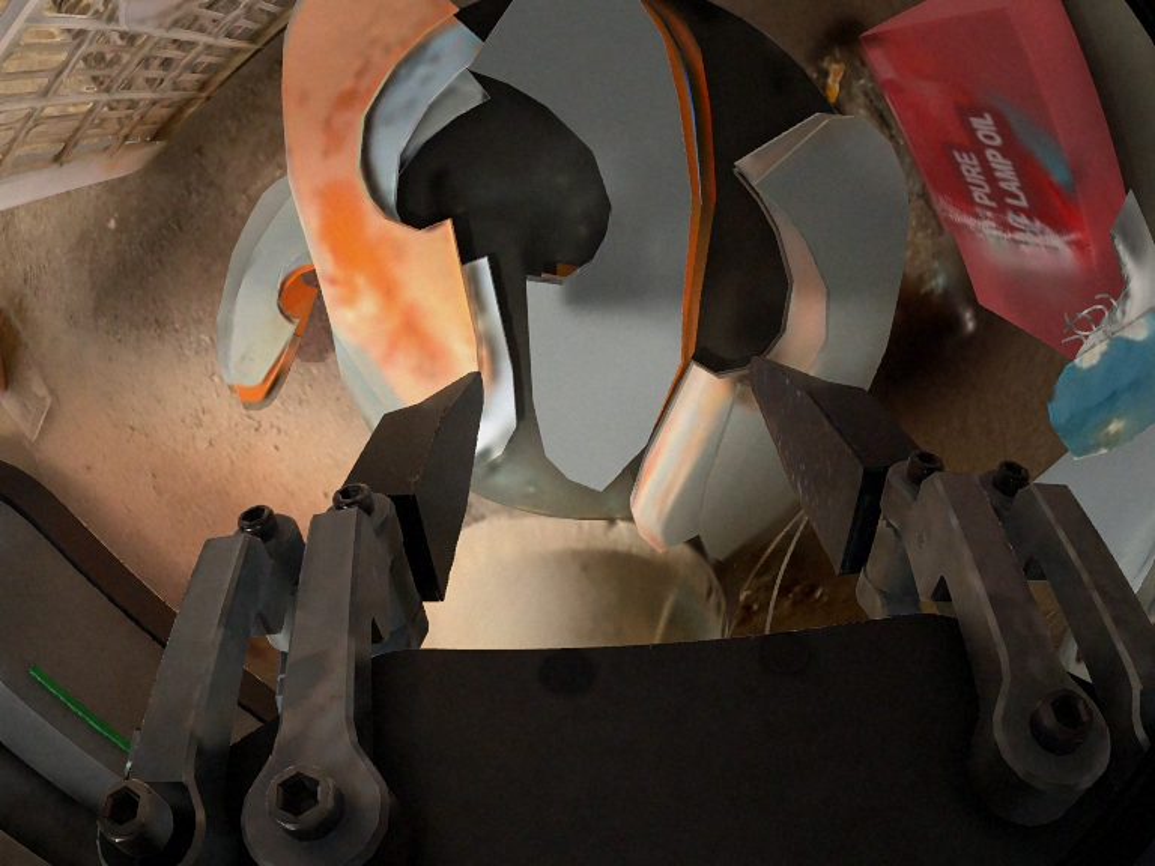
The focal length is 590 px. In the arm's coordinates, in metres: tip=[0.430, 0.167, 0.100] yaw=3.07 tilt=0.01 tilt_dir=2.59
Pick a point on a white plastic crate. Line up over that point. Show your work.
White plastic crate: at (35, 170)
Where the gripper would land: (605, 314)
Gap right in the picture ≈ -0.313 m
Gap up in the picture ≈ 0.100 m
Picture right, in the arm's axes = (cos(yaw), sin(yaw)) = (cos(3.07), sin(3.07)) = (-0.997, 0.072)
Picture up, in the arm's axes = (-sin(yaw), cos(yaw)) = (-0.072, -0.997)
Move = gap right × picture right + gap up × picture up = -0.313 × (-0.997, 0.072) + 0.100 × (-0.072, -0.997) = (0.305, -0.122) m
Goal = tip + move = (0.430, 0.167) + (0.305, -0.122) = (0.735, 0.045) m
Distance to move = √(0.305² + (-0.122)²) = 0.328 m
Lined up to begin with (within 0.02 m)? 0.328 ≥ 0.02, so no
